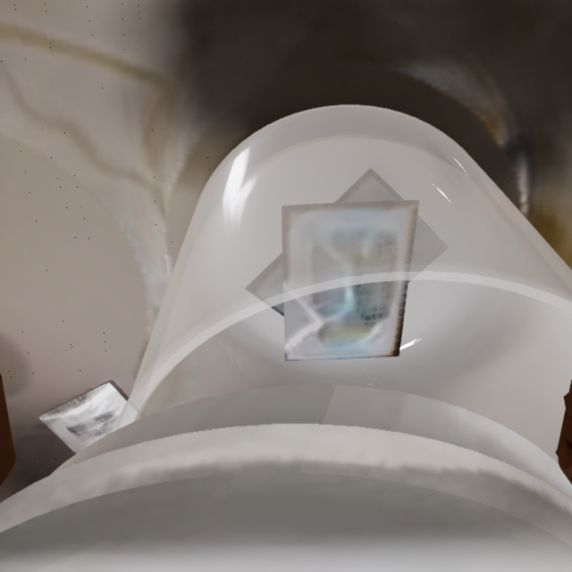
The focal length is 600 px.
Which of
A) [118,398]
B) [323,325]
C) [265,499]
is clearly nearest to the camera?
[265,499]

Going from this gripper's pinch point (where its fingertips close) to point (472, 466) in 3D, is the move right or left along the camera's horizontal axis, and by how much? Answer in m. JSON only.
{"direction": "right", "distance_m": 0.019}

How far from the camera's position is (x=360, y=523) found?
57 millimetres

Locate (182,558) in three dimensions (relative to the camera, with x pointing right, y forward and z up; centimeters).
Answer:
(-1.0, 5.8, -2.6)

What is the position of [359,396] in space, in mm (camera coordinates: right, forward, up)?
(8, 68, -12)

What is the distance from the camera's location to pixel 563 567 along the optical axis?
62 mm

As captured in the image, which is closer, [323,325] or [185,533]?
[185,533]

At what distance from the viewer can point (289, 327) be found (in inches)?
7.12

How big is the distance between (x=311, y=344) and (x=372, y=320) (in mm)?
20

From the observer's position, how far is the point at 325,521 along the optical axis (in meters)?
0.06

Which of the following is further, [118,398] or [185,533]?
[118,398]

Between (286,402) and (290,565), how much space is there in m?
0.02

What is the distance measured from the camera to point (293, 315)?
178 mm

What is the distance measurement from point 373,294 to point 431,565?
0.12 m

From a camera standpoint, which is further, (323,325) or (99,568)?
(323,325)

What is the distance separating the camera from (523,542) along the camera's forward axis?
6.0 centimetres

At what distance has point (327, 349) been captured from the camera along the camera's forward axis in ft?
0.61

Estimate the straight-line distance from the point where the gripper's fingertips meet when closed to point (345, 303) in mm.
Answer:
109

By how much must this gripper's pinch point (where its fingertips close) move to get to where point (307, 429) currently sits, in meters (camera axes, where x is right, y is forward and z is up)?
(0.002, -0.009, 0.001)

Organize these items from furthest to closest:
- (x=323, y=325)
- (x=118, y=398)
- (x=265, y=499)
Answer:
1. (x=118, y=398)
2. (x=323, y=325)
3. (x=265, y=499)

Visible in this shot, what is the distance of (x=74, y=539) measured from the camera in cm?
5.6

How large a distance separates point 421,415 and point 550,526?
0.02 metres

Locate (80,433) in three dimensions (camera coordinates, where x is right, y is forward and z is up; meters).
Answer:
(-0.074, 0.218, -0.053)

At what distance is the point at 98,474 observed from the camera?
0.06 meters
